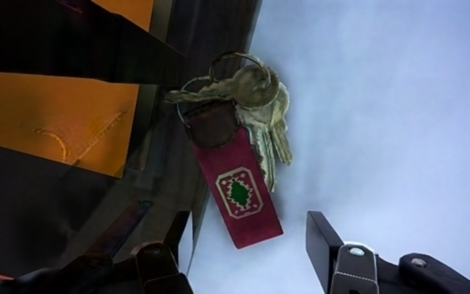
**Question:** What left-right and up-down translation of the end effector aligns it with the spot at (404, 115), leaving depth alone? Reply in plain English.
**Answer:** You'd go 8.5 centimetres right and 5.6 centimetres up.

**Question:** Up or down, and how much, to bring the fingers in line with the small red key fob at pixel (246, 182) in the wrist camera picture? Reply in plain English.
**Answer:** It's 2.1 centimetres up.

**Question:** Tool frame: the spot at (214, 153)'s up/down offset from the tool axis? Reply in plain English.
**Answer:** That's 3.7 centimetres up, gripper frame.

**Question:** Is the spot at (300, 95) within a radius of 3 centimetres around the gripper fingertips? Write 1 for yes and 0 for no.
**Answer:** 0

